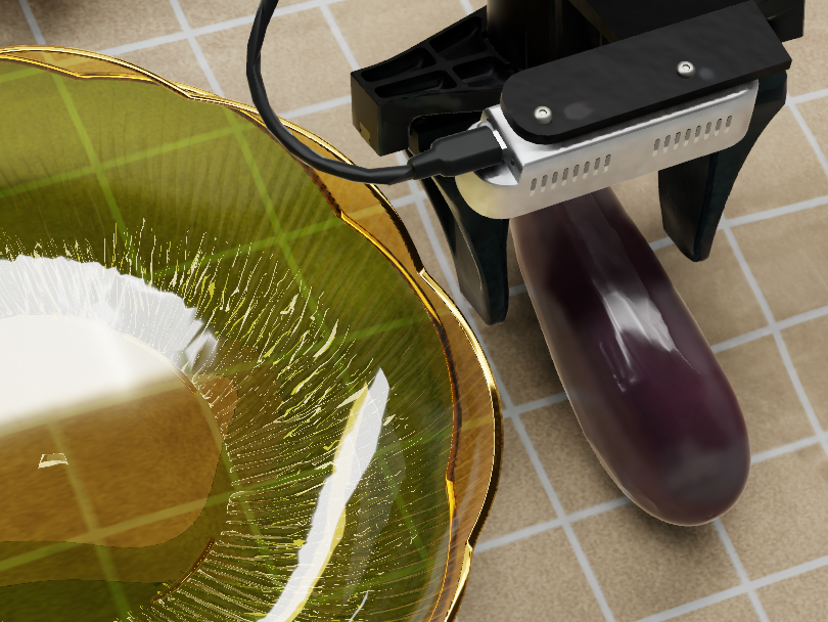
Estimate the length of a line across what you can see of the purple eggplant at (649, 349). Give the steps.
Physical size ≈ 4.6 cm
Opposite edges: (565, 392), (698, 326)
Size in pixels = √((698 - 565)² + (392 - 326)²) = 148 px
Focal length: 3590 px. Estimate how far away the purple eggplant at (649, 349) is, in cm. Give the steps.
Depth = focal length × physical size / size in pixels = 3590 × 4.6 / 148 = 111.6 cm
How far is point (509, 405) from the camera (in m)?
1.127
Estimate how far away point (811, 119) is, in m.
1.212
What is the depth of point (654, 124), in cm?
99.4
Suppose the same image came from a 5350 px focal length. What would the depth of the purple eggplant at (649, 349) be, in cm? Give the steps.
Depth = focal length × physical size / size in pixels = 5350 × 4.6 / 148 = 166.3 cm
